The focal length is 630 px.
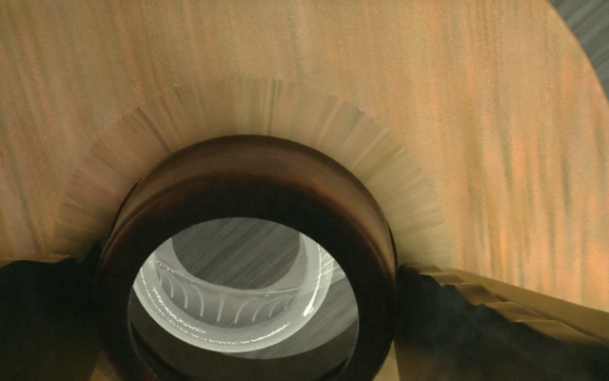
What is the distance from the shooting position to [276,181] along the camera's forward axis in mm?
82

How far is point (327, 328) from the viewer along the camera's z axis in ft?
0.651

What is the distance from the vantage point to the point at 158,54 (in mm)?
90

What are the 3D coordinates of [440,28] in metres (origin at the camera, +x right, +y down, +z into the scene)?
(0.019, -0.023, 0.089)

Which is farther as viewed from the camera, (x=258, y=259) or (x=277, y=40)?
(x=258, y=259)

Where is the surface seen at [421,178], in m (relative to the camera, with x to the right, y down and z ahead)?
(0.018, -0.002, 0.096)

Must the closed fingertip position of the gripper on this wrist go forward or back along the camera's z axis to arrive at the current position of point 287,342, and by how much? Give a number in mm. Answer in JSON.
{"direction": "forward", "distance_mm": 110}

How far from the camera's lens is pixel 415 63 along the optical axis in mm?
90

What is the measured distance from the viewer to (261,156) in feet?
0.289

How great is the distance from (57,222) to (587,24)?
145mm

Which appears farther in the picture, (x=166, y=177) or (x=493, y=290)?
(x=166, y=177)

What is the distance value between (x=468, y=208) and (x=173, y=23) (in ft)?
0.170

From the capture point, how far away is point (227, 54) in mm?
90

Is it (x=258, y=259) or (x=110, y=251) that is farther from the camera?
(x=258, y=259)

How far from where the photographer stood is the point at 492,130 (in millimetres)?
93

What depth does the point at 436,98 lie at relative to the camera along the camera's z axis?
9.2 cm

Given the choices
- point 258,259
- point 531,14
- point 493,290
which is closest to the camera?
point 493,290

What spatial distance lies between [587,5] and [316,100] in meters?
0.114

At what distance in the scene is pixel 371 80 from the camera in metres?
0.091

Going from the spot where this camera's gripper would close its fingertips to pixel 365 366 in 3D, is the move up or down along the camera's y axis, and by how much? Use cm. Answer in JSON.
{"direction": "down", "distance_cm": 1.8}

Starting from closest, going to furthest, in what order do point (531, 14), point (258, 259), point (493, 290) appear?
point (493, 290), point (531, 14), point (258, 259)

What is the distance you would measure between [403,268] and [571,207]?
0.029 m

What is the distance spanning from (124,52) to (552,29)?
0.061m

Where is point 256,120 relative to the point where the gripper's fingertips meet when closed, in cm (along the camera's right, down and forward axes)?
(0.1, -1.7, 0.3)

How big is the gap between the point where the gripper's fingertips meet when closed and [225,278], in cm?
10.5

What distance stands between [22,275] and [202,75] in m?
0.037

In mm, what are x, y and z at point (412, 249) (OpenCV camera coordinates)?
(17, 9, 100)
